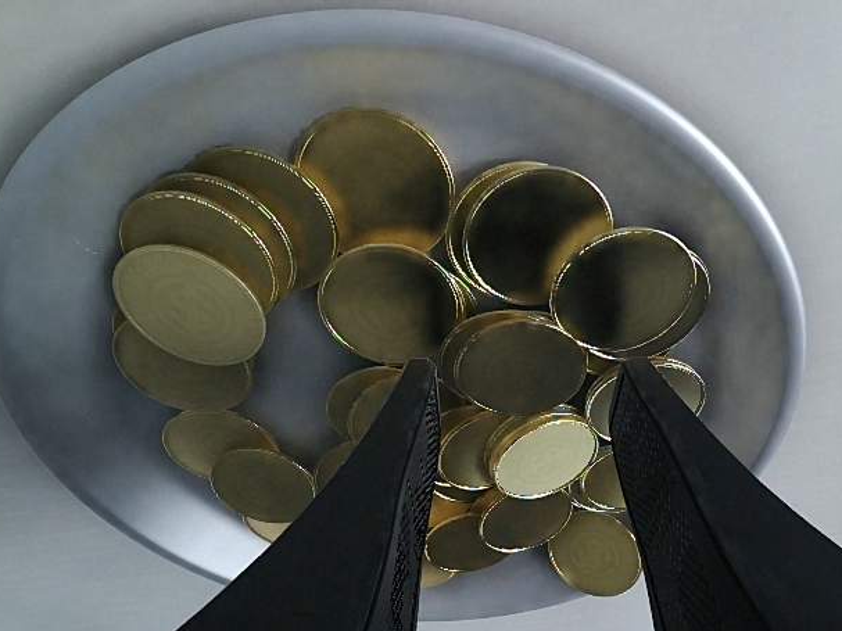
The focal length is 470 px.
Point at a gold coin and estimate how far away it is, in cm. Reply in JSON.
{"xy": [530, 350], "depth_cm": 11.6}
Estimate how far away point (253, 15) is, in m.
0.09
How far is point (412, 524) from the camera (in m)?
0.08
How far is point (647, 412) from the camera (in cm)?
8.9
